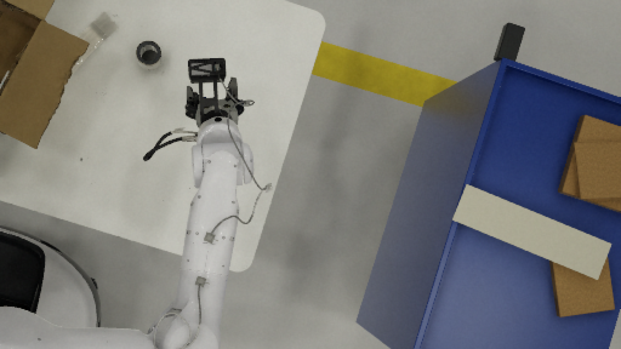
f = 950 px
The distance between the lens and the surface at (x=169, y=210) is 2.02 meters.
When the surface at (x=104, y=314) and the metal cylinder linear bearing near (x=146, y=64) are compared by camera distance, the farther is the surface at (x=104, y=314).
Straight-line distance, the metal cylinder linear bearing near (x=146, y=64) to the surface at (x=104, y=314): 0.99 meters.
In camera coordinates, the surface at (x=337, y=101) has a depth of 2.79 meters.
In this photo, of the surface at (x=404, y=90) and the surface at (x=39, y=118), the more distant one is the surface at (x=404, y=90).
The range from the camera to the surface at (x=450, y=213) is 1.99 meters.
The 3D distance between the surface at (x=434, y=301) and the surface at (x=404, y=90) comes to 0.99 meters.
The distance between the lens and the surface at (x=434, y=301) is 1.96 meters.
